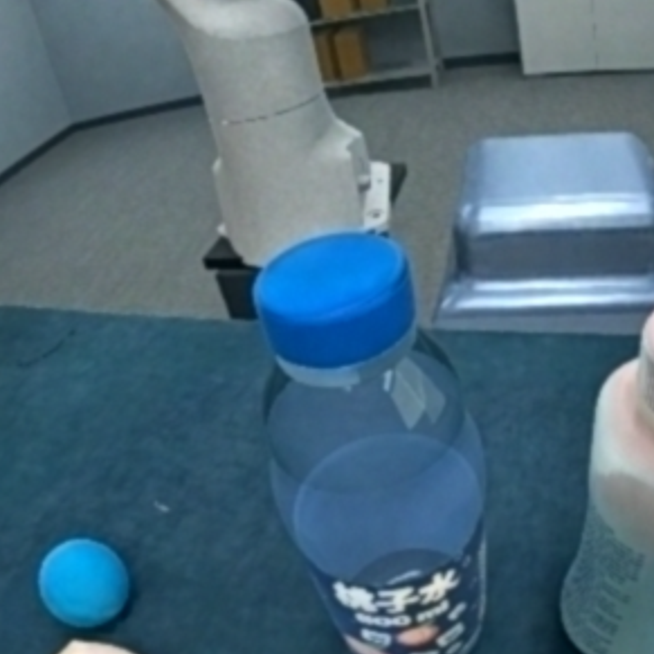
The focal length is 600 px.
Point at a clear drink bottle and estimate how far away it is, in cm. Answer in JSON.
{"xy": [369, 425], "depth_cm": 14.6}
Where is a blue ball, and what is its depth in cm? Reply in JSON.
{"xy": [73, 585], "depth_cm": 26.7}
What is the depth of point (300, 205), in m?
0.538
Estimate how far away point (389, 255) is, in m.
0.147
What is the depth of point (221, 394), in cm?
43.7
